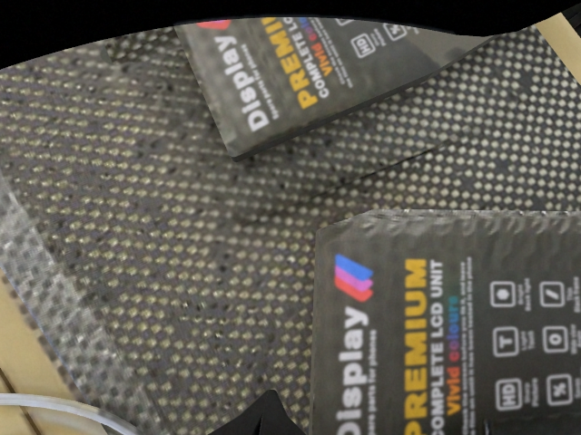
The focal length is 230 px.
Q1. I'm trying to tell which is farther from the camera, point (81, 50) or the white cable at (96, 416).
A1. point (81, 50)

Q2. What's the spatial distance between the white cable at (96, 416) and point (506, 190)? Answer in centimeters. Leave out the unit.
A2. 23.4

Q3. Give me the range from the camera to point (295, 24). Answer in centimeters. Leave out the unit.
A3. 12.1

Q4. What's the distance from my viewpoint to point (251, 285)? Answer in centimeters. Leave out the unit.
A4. 11.7

